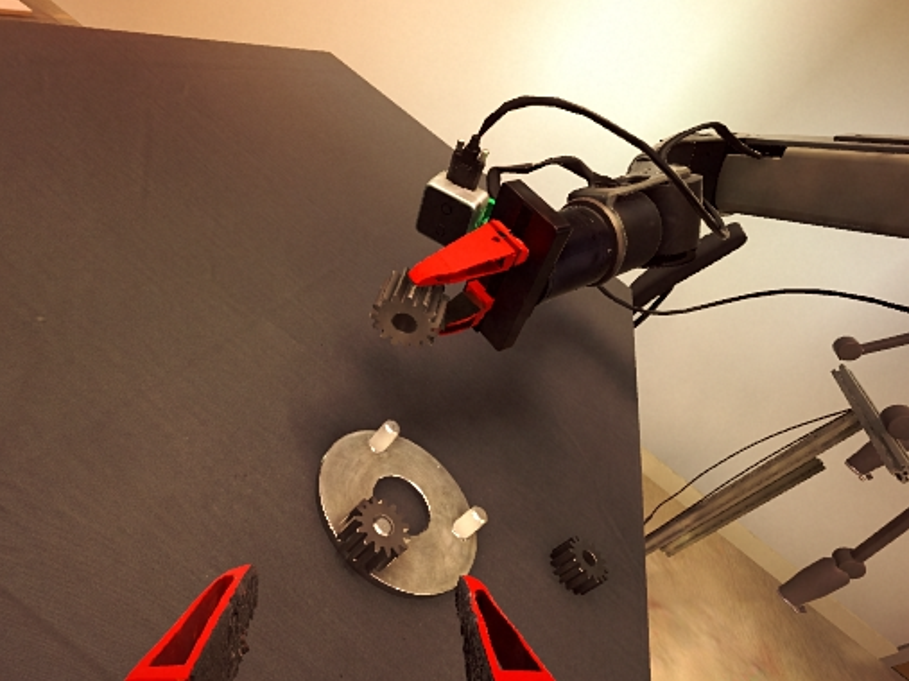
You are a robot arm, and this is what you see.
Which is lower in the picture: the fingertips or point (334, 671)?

point (334, 671)

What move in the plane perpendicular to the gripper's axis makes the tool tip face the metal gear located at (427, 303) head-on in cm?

right 3.5 centimeters, up 8.3 centimeters

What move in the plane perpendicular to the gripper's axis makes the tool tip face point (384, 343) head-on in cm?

right 1.2 centimeters, up 3.6 centimeters

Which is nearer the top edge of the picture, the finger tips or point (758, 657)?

the finger tips

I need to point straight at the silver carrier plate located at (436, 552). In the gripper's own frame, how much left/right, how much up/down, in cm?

right 4.9 centimeters, down 9.7 centimeters

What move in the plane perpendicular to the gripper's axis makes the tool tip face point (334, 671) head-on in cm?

left 1.8 centimeters, down 12.1 centimeters

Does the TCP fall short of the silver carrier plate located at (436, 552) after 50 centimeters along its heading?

no

